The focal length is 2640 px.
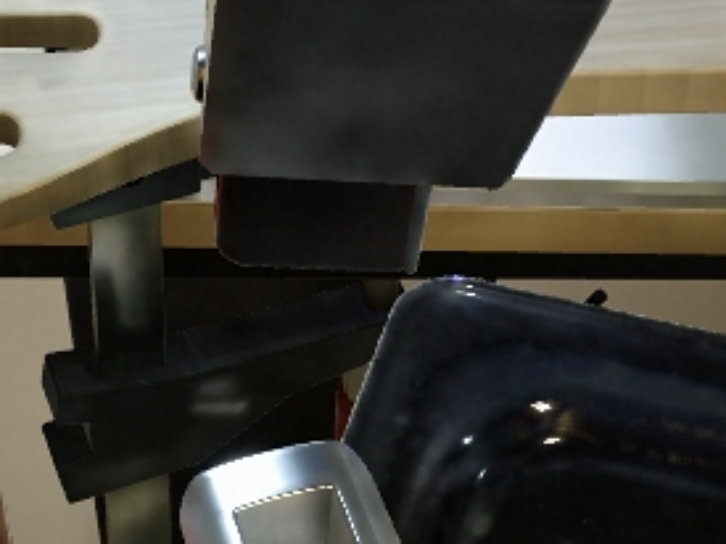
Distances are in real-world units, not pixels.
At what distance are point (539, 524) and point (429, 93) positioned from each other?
0.22 meters

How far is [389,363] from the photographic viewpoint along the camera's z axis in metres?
0.42

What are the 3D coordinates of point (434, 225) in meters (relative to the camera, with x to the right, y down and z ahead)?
(0.019, -0.012, 0.696)

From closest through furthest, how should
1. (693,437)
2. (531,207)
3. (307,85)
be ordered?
1. (307,85)
2. (693,437)
3. (531,207)

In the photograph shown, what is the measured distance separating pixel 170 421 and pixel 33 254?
6.2 cm

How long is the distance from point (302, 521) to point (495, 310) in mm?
164

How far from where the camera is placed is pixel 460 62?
7.60 inches

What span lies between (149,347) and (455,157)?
0.51 m

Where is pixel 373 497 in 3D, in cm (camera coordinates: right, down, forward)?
(0.1, 2.3, 27.2)

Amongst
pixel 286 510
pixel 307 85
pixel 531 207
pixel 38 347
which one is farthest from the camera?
pixel 38 347

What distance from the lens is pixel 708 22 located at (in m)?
0.28

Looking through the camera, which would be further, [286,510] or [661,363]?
[661,363]

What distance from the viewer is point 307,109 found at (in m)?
0.21

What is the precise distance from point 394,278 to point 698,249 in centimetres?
8.6

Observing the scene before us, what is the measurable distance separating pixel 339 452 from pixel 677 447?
15.5 cm

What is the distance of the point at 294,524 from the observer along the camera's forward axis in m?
0.27

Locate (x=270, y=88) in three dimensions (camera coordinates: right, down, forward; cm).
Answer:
(-0.7, -1.4, 20.2)

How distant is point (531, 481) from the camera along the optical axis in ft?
1.37

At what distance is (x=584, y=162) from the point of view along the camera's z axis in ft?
2.26

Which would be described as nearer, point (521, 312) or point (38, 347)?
point (521, 312)

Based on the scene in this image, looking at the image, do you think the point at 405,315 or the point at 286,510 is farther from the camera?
the point at 405,315

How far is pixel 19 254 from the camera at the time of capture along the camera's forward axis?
723 millimetres

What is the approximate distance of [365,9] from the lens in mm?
182
